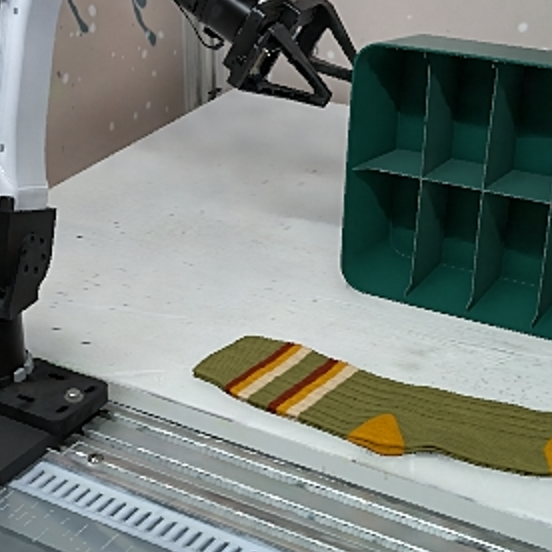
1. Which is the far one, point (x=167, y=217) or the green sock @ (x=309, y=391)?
I'd go with point (x=167, y=217).
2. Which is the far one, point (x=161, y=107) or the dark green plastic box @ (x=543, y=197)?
I'd go with point (x=161, y=107).
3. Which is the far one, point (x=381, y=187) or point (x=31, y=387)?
I'd go with point (x=381, y=187).
